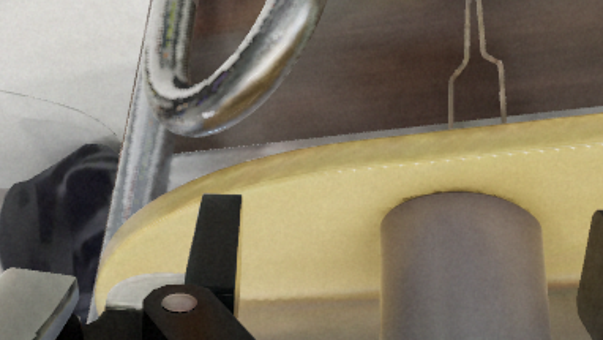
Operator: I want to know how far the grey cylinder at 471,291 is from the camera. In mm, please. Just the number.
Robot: 218
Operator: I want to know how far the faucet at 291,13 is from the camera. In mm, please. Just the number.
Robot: 291
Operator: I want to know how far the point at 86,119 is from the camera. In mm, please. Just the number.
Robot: 1703
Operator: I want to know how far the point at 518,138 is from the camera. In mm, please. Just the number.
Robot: 219
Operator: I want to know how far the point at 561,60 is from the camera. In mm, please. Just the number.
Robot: 422
